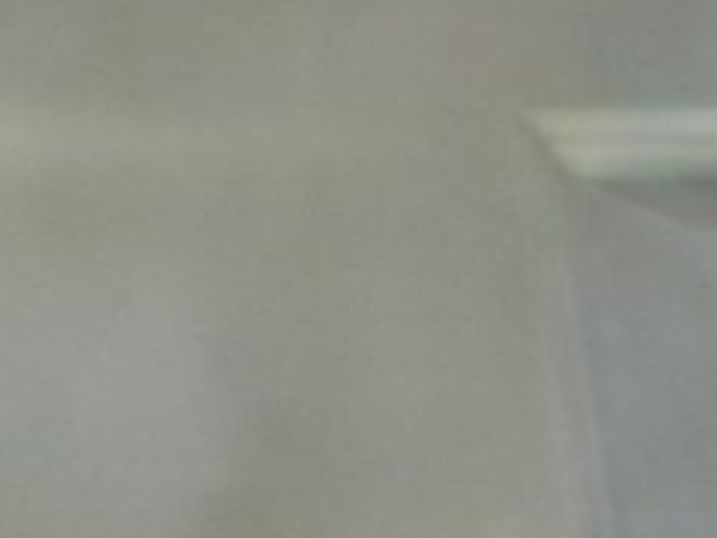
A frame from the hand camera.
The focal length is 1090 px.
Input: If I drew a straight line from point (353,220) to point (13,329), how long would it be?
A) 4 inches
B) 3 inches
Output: A)
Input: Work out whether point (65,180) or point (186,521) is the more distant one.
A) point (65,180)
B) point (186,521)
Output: A)
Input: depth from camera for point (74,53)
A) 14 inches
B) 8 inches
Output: A)
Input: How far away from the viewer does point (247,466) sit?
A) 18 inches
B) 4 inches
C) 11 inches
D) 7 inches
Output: C)
